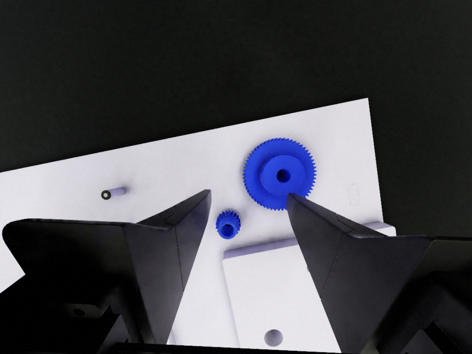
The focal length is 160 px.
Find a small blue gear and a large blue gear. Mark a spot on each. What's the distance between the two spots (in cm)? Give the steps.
Small blue gear: pixel (232, 218), depth ≈ 13.6 cm
Large blue gear: pixel (262, 180), depth ≈ 12.4 cm
Offset across the image ≈ 4.0 cm
Depth offset = 13.6 - 12.4 = 1.2 cm
Straight-line distance = √(offset across the image² + depth offset²) = √(4.0² + 1.2²) = 4.2 cm
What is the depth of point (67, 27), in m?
0.139
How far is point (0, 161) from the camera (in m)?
0.149
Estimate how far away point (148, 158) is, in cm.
14.2
